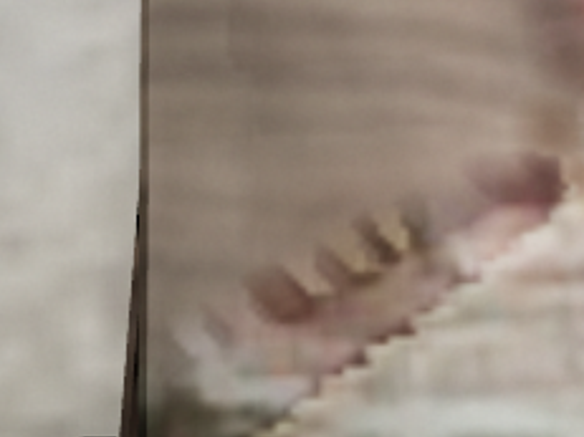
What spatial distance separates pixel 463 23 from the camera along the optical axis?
0.212 ft

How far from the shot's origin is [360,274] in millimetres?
61

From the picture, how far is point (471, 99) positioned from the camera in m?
0.063

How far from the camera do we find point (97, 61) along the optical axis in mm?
106

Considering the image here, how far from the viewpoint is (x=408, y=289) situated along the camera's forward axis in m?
0.061

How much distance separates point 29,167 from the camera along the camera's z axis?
104 millimetres

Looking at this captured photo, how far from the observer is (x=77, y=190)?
10.3cm

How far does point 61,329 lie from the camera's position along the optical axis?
100 mm

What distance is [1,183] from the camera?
10.4 centimetres
